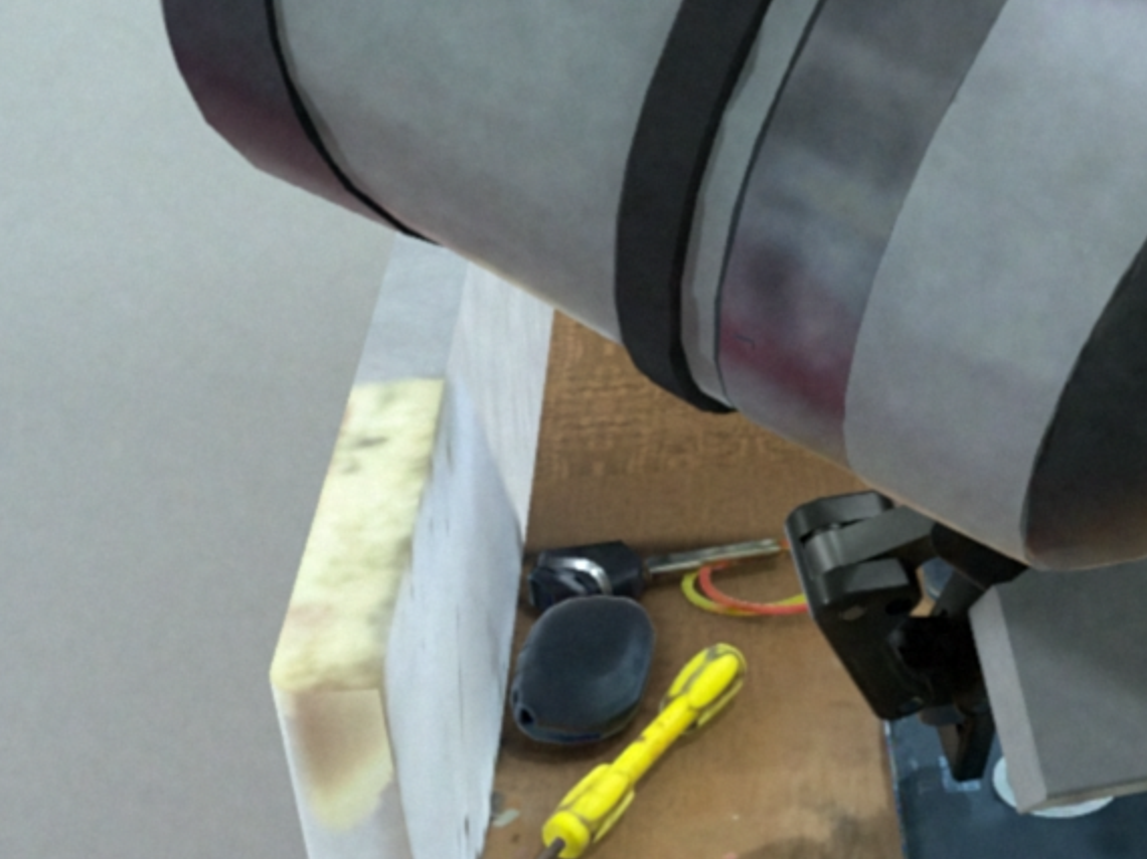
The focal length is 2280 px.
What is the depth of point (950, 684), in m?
0.521
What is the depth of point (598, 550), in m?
0.672
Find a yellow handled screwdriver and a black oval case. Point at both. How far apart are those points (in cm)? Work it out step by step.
Yellow handled screwdriver: at (608, 785), depth ≈ 56.5 cm
Black oval case: at (580, 654), depth ≈ 61.1 cm
Gap across the image ≈ 3.1 cm
Depth gap = 61.1 − 56.5 = 4.6 cm
Straight-line distance = √(gap across the image² + depth gap²) = √(3.1² + 4.6²) = 5.5 cm
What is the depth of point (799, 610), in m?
0.643
